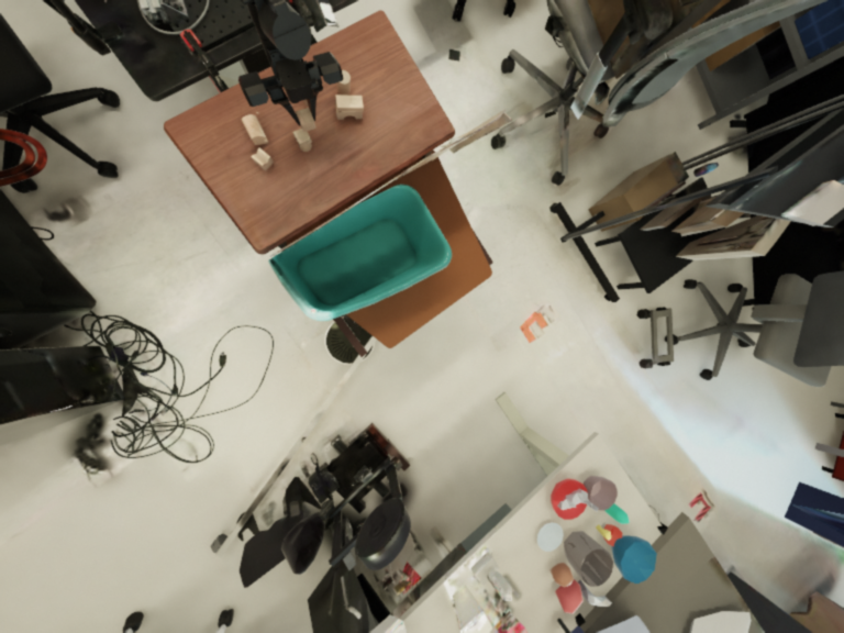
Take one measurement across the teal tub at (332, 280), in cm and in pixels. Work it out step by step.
Real size ≈ 40.2 cm
Opposite edges: (290, 295), (433, 219)
Size in the image = √((433 - 290)² + (295 - 219)²) = 162 px
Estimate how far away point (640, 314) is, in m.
1.828
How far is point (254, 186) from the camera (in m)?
0.721
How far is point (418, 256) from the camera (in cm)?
93.4
